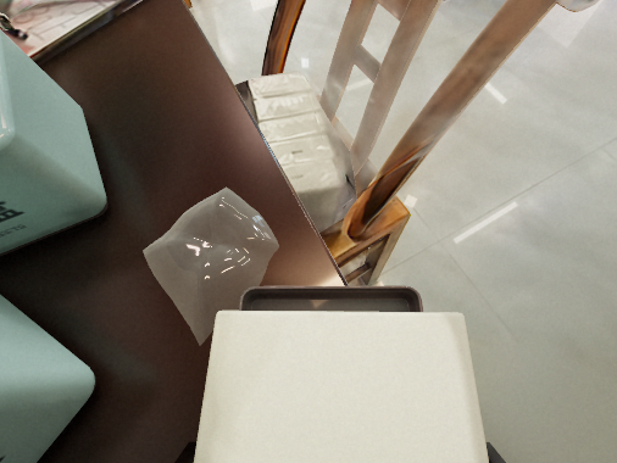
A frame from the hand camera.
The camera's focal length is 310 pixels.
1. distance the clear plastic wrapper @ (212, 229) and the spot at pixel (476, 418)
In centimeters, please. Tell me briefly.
17.2 cm
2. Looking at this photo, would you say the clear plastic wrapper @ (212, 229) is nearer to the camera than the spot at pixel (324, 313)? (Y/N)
N
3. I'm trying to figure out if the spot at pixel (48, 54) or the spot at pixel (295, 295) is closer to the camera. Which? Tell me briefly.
It's the spot at pixel (295, 295).
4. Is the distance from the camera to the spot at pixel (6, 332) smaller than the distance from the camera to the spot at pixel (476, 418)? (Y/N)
N
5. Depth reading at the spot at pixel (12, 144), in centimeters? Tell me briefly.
Its depth is about 16.1 cm.
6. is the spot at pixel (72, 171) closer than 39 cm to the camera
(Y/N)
Y
